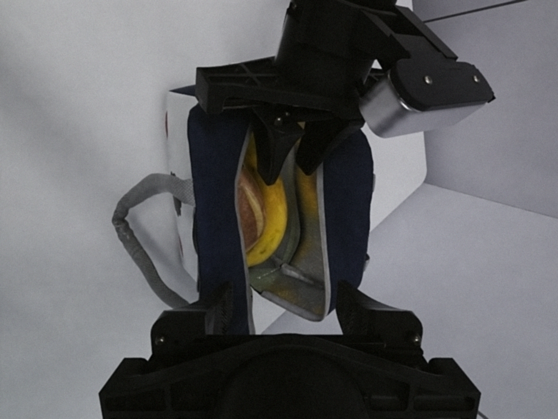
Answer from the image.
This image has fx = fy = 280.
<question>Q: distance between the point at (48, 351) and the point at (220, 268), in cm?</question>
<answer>29.9 cm</answer>
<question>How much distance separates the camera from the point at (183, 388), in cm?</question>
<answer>11.2 cm</answer>
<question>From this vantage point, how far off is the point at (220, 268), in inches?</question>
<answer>9.1 in</answer>
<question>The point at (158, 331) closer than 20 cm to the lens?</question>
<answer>Yes</answer>
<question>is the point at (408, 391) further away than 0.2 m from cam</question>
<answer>No</answer>
